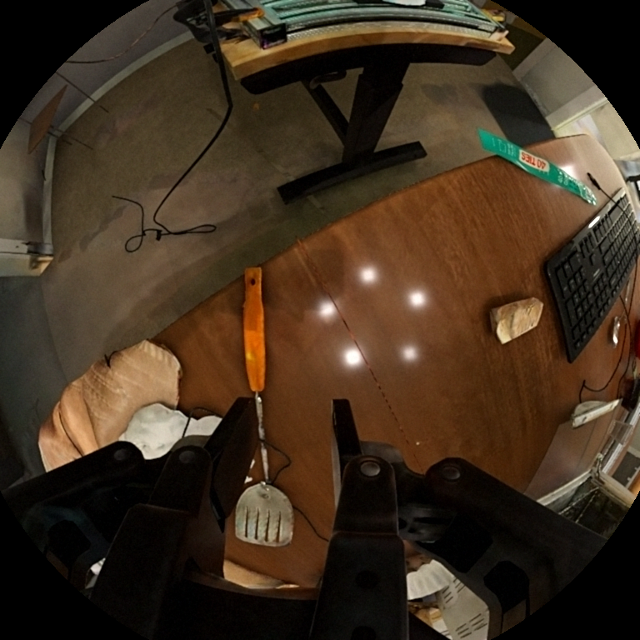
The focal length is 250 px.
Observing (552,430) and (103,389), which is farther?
(552,430)

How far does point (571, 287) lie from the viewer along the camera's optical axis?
19.3 cm

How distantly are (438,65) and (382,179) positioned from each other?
105.8 cm

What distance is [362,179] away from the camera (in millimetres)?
925

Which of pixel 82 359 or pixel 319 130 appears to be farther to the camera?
pixel 82 359

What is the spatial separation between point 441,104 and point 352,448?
156.3 centimetres

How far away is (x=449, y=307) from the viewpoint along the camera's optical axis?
0.212 metres

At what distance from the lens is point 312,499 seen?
0.771 feet

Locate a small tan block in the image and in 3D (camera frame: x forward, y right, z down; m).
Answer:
(517,318), at (0.187, 0.188, -0.001)

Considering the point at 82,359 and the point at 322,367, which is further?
the point at 82,359

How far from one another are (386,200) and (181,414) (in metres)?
0.280

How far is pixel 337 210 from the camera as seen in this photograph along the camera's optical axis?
0.941m

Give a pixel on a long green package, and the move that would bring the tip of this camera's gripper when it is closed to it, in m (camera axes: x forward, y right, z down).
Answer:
[507,150], offset (0.090, 0.232, -0.239)

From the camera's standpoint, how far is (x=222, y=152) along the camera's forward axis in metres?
0.897

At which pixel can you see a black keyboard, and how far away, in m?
[592,260], 0.189 m

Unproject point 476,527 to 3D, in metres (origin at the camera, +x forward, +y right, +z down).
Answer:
(0.037, 0.038, 0.050)

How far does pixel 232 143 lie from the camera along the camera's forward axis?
89.2 cm

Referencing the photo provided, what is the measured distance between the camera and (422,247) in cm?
20.6

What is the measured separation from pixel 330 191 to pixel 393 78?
2.011 feet

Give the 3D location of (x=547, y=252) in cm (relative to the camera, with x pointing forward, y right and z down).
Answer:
(20.7, 27.8, -8.3)
